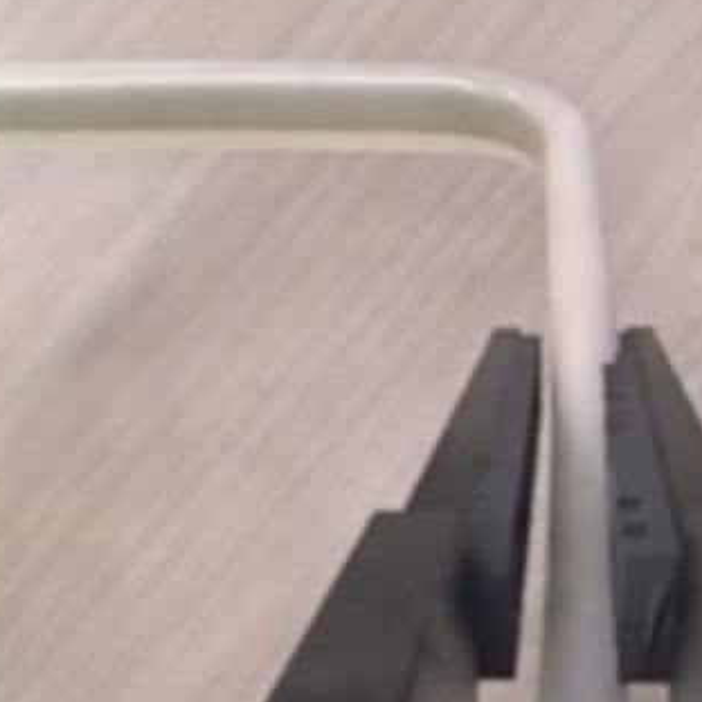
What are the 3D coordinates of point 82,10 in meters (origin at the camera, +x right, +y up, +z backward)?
(-0.069, 0.092, -0.259)

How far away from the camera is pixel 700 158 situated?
0.173 meters

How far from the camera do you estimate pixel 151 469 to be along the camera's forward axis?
0.205 meters

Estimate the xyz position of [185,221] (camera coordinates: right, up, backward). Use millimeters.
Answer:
(-40, 31, -224)

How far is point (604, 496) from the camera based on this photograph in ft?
0.207

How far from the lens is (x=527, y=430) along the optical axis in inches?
2.46

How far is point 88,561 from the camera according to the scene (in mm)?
204

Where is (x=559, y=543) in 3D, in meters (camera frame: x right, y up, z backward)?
(0.020, -0.019, -0.061)

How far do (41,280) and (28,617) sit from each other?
0.095 meters

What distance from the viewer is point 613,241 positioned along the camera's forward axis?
0.575ft

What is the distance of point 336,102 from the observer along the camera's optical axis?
0.148m

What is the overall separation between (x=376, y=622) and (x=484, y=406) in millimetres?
38

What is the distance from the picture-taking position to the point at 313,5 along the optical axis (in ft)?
0.754

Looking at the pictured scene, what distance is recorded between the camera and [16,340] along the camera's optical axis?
23.3cm
